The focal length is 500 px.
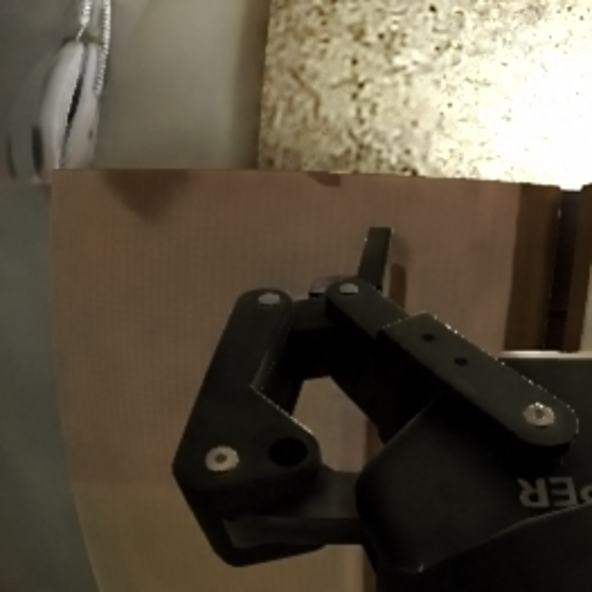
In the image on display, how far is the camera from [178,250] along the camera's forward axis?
0.237m

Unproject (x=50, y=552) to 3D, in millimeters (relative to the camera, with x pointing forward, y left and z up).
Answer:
(852, 525, -515)

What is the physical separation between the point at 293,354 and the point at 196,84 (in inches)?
21.30

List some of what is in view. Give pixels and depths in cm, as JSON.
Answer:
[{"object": "phone handset", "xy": [79, 142], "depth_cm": 60.4}]

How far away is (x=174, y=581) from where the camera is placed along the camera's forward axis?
285 millimetres

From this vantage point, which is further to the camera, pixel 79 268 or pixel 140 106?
pixel 140 106

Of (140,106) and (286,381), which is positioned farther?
(140,106)

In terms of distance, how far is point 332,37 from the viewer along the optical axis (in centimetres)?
48.5

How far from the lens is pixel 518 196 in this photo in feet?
0.591

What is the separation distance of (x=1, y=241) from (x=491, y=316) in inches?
31.55

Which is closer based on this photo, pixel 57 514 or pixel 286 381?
pixel 286 381

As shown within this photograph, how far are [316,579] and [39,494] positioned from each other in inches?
31.12

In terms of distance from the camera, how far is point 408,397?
102 millimetres

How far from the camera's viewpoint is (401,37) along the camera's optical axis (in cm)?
45.9

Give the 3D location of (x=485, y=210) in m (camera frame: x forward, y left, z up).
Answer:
(0.186, -0.075, 0.034)

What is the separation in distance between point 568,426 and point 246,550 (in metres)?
0.060

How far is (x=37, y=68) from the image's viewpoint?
667 mm

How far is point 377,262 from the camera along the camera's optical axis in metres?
0.133
